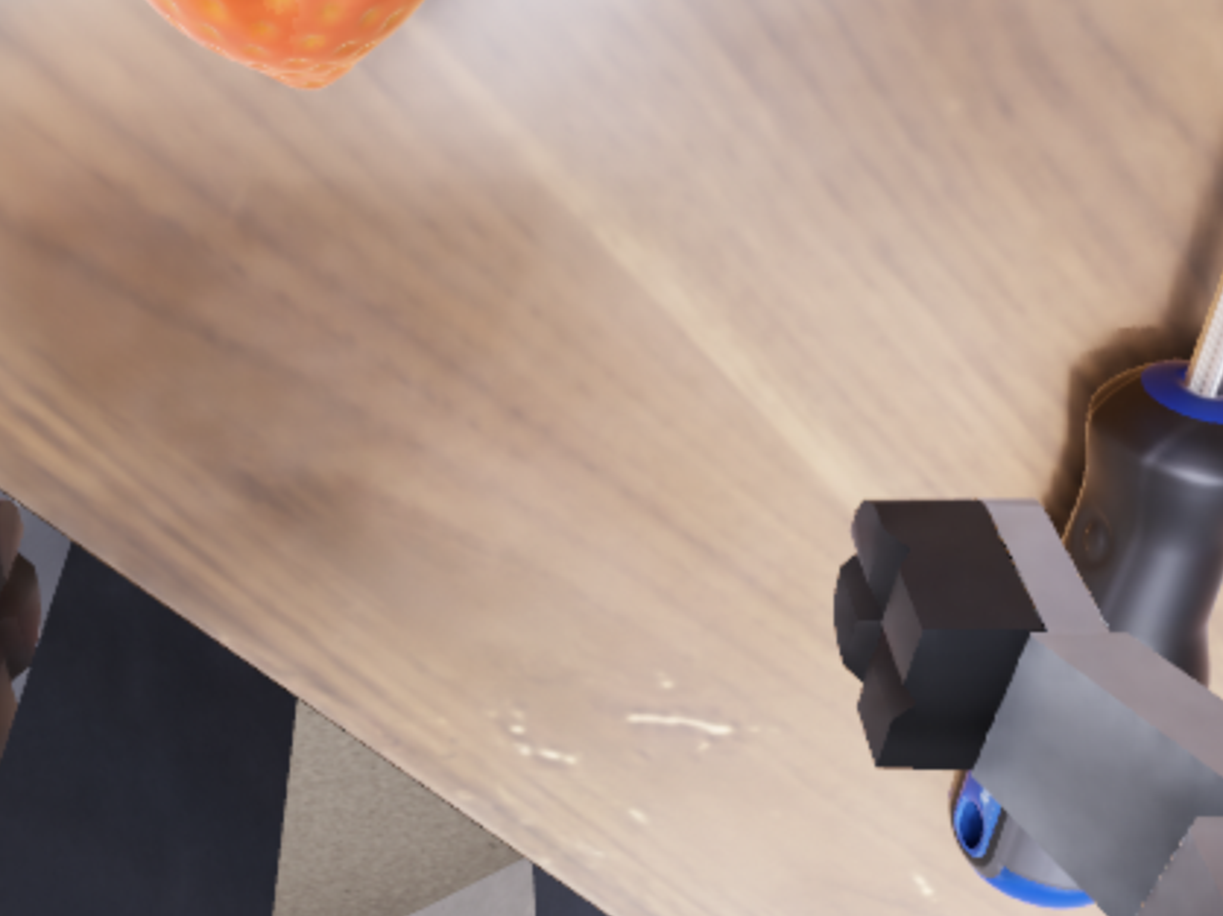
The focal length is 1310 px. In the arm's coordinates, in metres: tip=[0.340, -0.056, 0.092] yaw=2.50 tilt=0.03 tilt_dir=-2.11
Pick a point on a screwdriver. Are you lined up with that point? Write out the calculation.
Screwdriver: pixel (1203, 431)
Where the gripper would land: (439, 140)
Error right in the picture ≈ 0.112 m
Error up in the picture ≈ -0.034 m
Picture right, in the arm's axes = (cos(yaw), sin(yaw)) = (cos(2.50), sin(2.50)) = (-0.801, 0.598)
Picture up, in the arm's axes = (-sin(yaw), cos(yaw)) = (-0.598, -0.801)
Move = error right × picture right + error up × picture up = 0.112 × (-0.801, 0.598) + (-0.034) × (-0.598, -0.801) = (-0.069, 0.094) m
Goal = tip + move = (0.340, -0.056) + (-0.069, 0.094) = (0.271, 0.038) m
Length of the move = √((-0.069)² + 0.094²) = 0.117 m
Lined up (within 0.02 m)? 0.117 ≥ 0.02, so no
